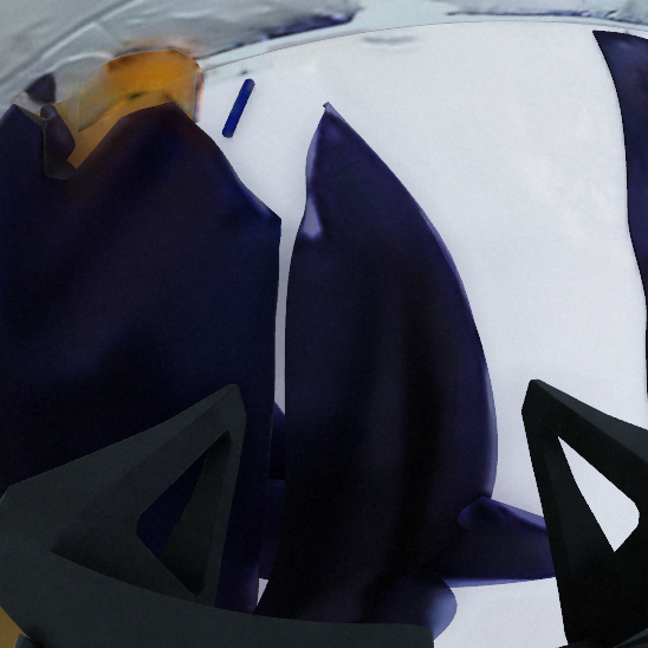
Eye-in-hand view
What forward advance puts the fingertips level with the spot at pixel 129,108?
approximately 0.112 m
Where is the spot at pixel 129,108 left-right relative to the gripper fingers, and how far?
left: 0.142 m
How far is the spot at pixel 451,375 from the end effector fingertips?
approximately 0.037 m
